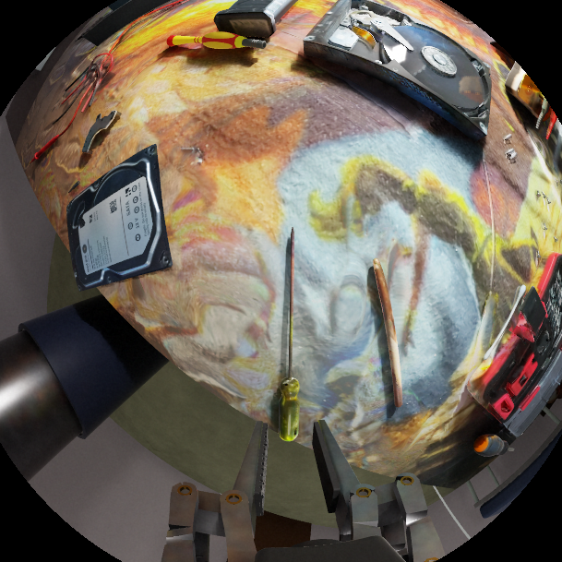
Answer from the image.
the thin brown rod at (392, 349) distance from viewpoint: 13 cm
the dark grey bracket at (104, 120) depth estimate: 12 cm
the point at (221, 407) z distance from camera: 106 cm
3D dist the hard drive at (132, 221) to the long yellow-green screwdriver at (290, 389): 17 cm
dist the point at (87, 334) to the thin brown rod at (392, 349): 33 cm
